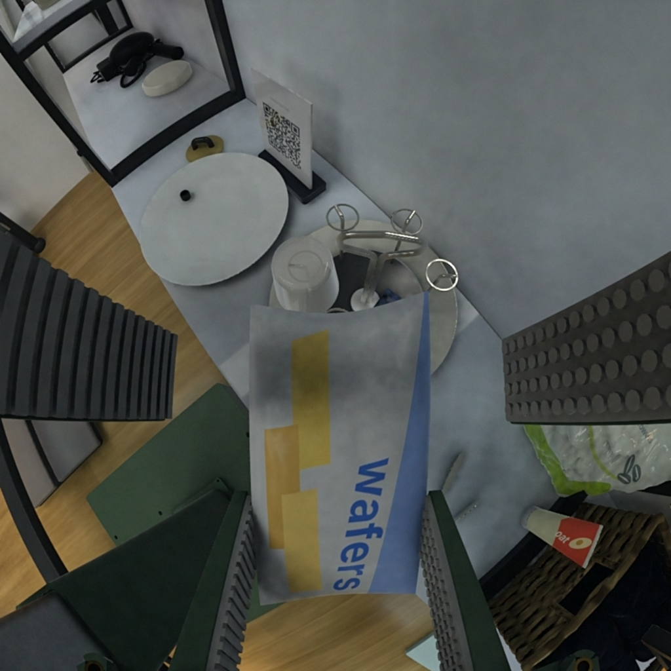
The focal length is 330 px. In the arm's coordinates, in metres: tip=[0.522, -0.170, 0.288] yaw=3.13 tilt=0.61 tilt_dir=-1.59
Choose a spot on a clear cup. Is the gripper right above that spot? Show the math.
Clear cup: at (299, 275)
Going straight down, the gripper lands at: (335, 435)
Gap right in the picture ≈ -0.038 m
Gap up in the picture ≈ 0.176 m
Picture right, in the arm's axes = (cos(yaw), sin(yaw)) = (cos(3.13), sin(3.13)) = (-1.000, 0.012)
Picture up, in the arm's axes = (-sin(yaw), cos(yaw)) = (-0.012, -1.000)
Move = gap right · picture right + gap up · picture up = -0.038 · (-1.000, 0.012) + 0.176 · (-0.012, -1.000) = (0.036, -0.176) m
Goal = tip + move = (0.522, -0.170) + (0.036, -0.176) = (0.558, -0.346) m
Distance to move = √(0.036² + (-0.176)²) = 0.180 m
Lined up (within 0.02 m)? 0.180 ≥ 0.02, so no
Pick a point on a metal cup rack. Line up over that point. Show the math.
Metal cup rack: at (365, 290)
Going straight down, the gripper lands at: (335, 435)
Gap right in the picture ≈ 0.038 m
Gap up in the picture ≈ 0.185 m
Picture right, in the arm's axes = (cos(yaw), sin(yaw)) = (cos(3.13), sin(3.13)) = (-1.000, 0.012)
Picture up, in the arm's axes = (-sin(yaw), cos(yaw)) = (-0.012, -1.000)
Move = gap right · picture right + gap up · picture up = 0.038 · (-1.000, 0.012) + 0.185 · (-0.012, -1.000) = (-0.040, -0.185) m
Goal = tip + move = (0.522, -0.170) + (-0.040, -0.185) = (0.482, -0.355) m
Distance to move = √((-0.040)² + (-0.185)²) = 0.189 m
Lined up before the move (within 0.02 m)? 0.189 ≥ 0.02, so no
